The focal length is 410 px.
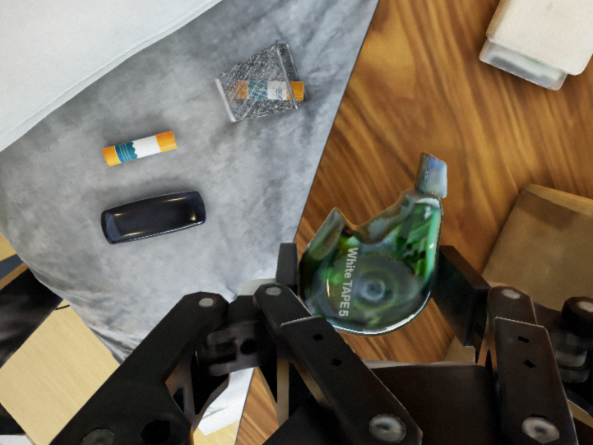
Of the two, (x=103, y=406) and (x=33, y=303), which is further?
(x=33, y=303)

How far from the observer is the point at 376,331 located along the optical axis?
6.27 inches

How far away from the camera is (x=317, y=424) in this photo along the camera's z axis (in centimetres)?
7.9

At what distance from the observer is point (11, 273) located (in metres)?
0.804

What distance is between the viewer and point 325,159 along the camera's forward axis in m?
0.199

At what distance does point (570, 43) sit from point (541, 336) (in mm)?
142

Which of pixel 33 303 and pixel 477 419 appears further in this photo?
pixel 33 303

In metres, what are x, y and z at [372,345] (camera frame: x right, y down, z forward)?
(0.043, 0.070, 0.237)

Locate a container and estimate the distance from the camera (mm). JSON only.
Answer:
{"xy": [234, 116], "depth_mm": 627}

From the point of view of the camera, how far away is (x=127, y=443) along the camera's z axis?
7.0 centimetres

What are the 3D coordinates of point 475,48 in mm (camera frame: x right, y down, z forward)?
(81, -78, 188)

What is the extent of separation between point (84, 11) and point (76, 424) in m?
0.472

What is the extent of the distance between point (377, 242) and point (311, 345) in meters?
0.065

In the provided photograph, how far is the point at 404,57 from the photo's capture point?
18.7 cm

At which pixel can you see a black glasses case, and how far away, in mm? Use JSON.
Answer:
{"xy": [127, 226], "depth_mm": 641}

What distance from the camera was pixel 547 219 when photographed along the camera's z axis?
0.188 meters

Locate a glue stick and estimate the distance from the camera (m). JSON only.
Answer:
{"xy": [116, 157], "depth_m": 0.606}

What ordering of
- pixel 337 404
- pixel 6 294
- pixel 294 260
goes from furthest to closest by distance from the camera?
pixel 6 294
pixel 294 260
pixel 337 404

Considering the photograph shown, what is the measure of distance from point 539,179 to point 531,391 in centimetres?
16.5

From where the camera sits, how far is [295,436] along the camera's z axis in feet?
0.251
